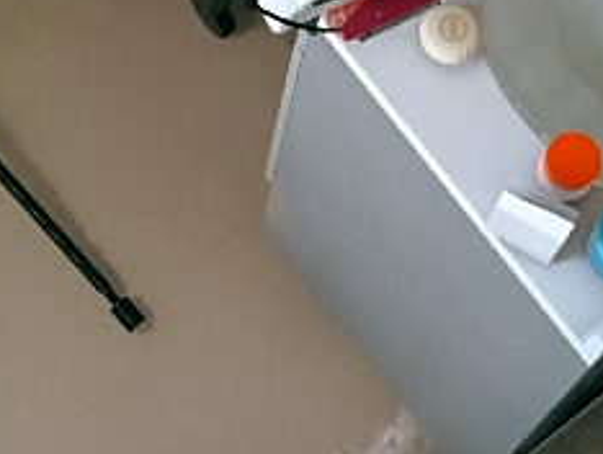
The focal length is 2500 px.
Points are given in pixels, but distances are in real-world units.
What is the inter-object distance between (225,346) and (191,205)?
0.647ft

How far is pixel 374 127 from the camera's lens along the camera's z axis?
2569mm

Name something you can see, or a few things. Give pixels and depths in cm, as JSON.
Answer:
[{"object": "cream round soap", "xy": [439, 29], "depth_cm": 245.3}, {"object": "white box", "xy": [524, 215], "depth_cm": 234.0}]

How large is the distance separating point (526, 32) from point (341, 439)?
2.854 feet

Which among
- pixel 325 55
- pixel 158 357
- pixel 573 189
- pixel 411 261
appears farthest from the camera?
pixel 158 357

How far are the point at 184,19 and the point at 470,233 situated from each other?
38.68 inches

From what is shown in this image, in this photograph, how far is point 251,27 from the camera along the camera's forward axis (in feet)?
11.15

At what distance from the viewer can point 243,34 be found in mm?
3394

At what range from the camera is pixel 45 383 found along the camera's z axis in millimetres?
3251

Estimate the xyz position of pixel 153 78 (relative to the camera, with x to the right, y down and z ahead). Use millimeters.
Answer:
(-200, -200, 3368)

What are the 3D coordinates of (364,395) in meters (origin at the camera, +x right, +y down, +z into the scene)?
(0.083, 0.221, 3.279)

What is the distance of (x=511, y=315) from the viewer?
257.1cm

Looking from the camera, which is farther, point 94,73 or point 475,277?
point 94,73

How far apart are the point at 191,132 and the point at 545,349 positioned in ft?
3.06

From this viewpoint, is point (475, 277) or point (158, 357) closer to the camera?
point (475, 277)

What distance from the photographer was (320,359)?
3287 mm

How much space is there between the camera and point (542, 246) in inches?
93.96

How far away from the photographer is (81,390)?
10.669 feet
